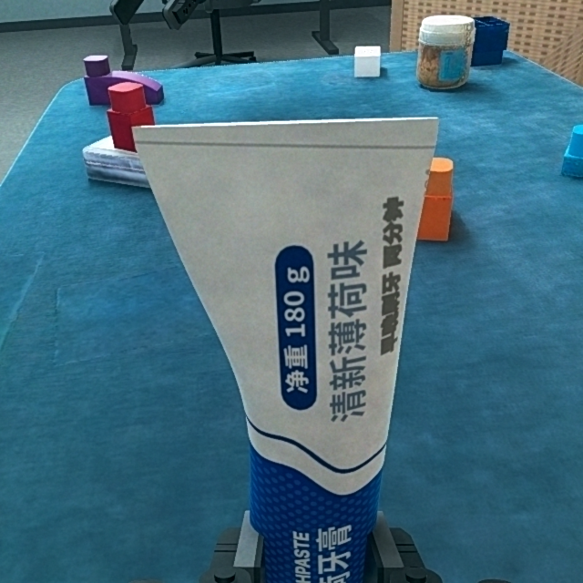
shallower of the spot at [121, 348] and the small white box at [363, 59] - The spot at [121, 348].
the jar at [443, 73] camera depth - 80.9 centimeters.
direct distance the small white box at [363, 59]–the spot at [2, 516] - 77.7 centimeters.
the spot at [219, 256] depth from viewpoint - 12.7 centimeters.
the spot at [2, 516] distance from viewpoint - 28.9 centimeters.
the spot at [197, 143] depth value - 11.8 centimeters.
distance the jar at [443, 73] to the spot at [197, 143] - 76.9 centimeters.
